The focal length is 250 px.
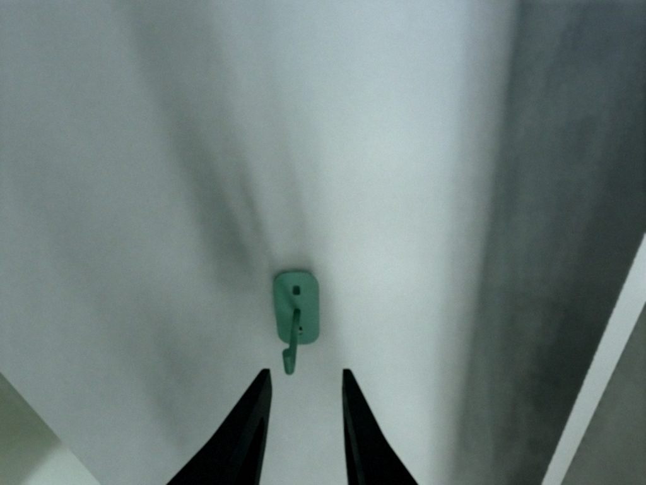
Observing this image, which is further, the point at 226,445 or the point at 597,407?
the point at 597,407

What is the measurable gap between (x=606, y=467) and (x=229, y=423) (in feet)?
0.77

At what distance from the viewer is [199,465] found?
5.5 cm

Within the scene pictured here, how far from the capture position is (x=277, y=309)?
128 millimetres

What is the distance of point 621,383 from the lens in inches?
5.43

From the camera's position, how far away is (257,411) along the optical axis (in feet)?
0.26

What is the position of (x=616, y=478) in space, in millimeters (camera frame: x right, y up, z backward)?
(173, -139, -147)

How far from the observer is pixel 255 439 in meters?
0.08

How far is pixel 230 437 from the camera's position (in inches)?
2.48

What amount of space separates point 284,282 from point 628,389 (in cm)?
19.4

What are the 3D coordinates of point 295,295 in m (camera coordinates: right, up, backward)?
(-0.014, -0.027, -0.125)

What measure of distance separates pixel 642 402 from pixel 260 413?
0.19 metres

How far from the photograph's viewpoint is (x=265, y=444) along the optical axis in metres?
0.09

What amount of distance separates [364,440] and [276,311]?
77 mm

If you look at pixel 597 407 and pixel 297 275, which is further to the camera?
pixel 597 407

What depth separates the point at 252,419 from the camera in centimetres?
7.3

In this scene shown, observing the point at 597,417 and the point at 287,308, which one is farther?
the point at 597,417
